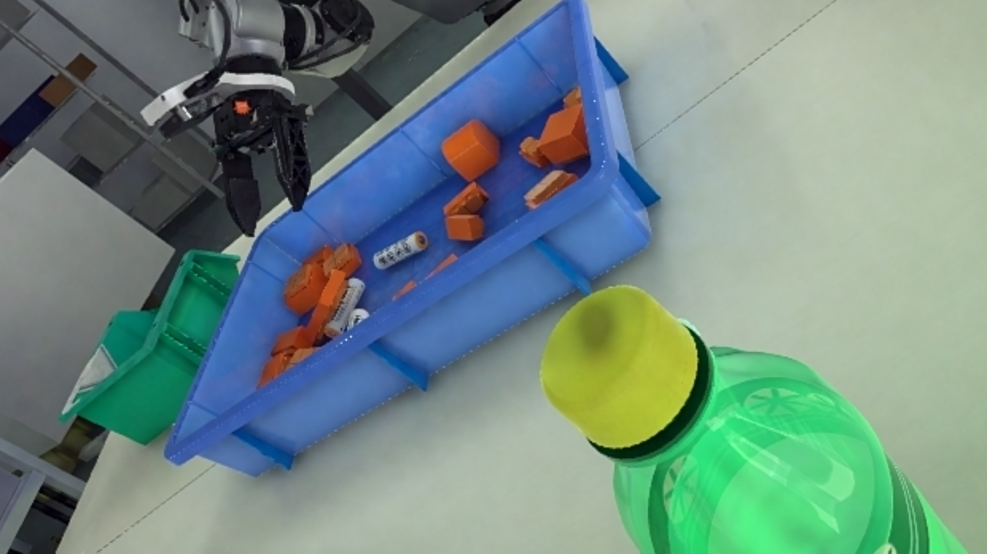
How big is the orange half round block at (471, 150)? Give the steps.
Physical size ≈ 4.3 cm
Opposite edges: (451, 165), (493, 135)
Size in the image = sqrt((493 - 451)^2 + (165 - 135)^2) = 52 px
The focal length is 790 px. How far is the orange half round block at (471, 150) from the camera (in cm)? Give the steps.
Distance from the camera = focal length * physical size / size in the image = 790 * 4.3 / 52 = 65.3 cm
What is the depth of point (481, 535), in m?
0.378
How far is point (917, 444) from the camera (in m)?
0.271
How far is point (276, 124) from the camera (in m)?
0.627
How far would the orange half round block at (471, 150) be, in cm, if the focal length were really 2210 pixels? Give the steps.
Distance from the camera = focal length * physical size / size in the image = 2210 * 4.3 / 52 = 182.8 cm
